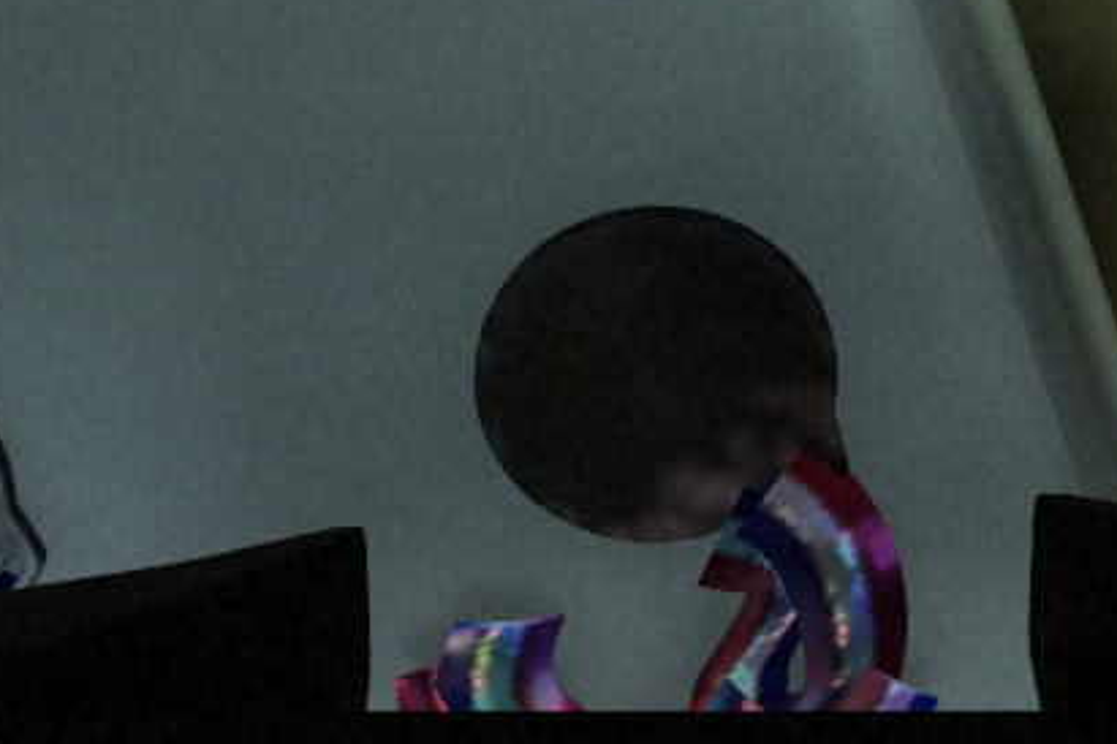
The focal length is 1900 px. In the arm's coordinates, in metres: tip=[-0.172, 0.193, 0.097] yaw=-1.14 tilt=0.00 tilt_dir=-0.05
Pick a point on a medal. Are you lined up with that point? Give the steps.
Medal: at (591, 416)
Spot straight below the gripper: (694, 383)
Gap right in the picture ≈ -0.012 m
Gap up in the picture ≈ -0.004 m
Picture right, in the arm's axes = (cos(yaw), sin(yaw)) = (cos(-1.14), sin(-1.14)) = (0.418, -0.909)
Picture up, in the arm's axes = (-sin(yaw), cos(yaw)) = (0.909, 0.418)
Move = gap right × picture right + gap up × picture up = -0.012 × (0.418, -0.909) + (-0.004) × (0.909, 0.418) = (-0.009, 0.009) m
Target = tip + move = (-0.172, 0.193) + (-0.009, 0.009) = (-0.181, 0.202) m
Length of the move = √((-0.009)² + 0.009²) = 0.013 m
Lined up (within 0.02 m)? 0.013 < 0.02, so yes
